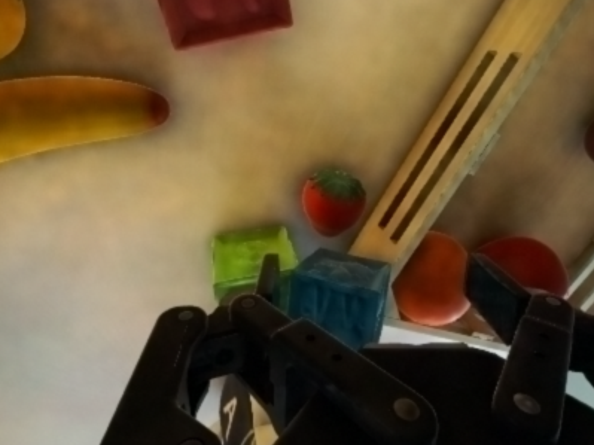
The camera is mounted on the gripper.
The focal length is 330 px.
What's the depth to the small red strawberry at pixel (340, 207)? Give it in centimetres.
In this image, the depth of the small red strawberry at pixel (340, 207) is roughly 21.7 cm.
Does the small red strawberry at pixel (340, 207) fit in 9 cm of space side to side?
yep
